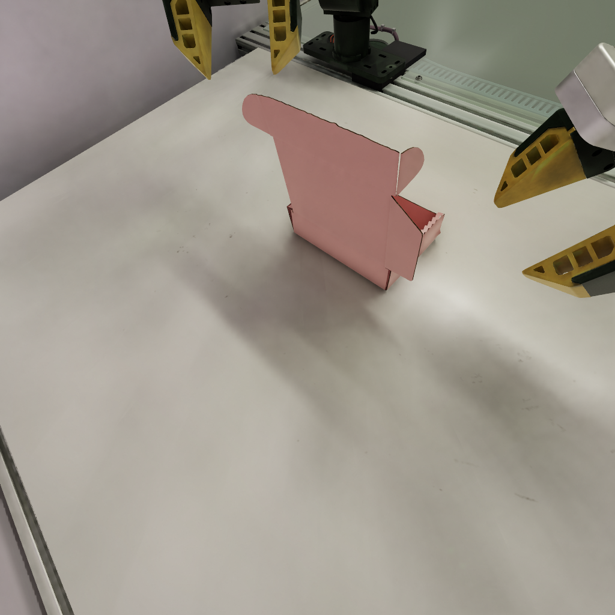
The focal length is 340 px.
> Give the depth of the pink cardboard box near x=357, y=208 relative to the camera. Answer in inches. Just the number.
12.3
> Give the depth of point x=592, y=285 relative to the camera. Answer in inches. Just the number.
8.3
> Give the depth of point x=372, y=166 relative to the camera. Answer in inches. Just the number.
10.2
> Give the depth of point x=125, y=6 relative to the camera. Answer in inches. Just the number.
23.6
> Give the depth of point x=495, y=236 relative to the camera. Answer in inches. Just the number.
15.9
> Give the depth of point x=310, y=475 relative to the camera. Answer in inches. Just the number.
11.9
